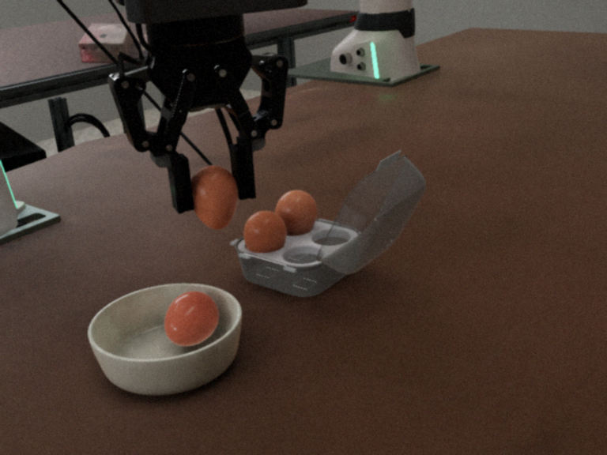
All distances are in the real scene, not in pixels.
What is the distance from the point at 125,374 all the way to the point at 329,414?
0.15 meters

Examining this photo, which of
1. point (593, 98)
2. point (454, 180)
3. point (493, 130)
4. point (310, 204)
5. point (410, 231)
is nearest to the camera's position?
point (310, 204)

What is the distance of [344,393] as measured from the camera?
1.718 ft

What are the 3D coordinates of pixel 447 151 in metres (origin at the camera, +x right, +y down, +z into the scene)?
(0.210, -0.111, 1.043)

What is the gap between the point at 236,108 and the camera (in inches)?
22.30

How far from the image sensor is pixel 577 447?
18.04 inches

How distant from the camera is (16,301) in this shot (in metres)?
0.69

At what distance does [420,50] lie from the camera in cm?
183.4

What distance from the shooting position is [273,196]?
2.989 ft

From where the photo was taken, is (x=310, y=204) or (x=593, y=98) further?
(x=593, y=98)

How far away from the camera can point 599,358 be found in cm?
54.7

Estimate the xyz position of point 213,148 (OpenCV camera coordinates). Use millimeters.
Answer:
(-142, -125, 1125)

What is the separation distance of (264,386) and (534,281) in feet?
0.93

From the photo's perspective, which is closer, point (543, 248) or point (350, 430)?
point (350, 430)

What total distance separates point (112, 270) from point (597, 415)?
18.73 inches

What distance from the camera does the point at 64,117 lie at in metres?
1.64

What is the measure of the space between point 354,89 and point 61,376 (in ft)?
3.34

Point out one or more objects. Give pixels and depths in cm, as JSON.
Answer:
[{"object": "brown egg", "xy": [206, 186], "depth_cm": 58.1}, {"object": "reddish egg", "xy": [201, 319], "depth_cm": 57.1}]
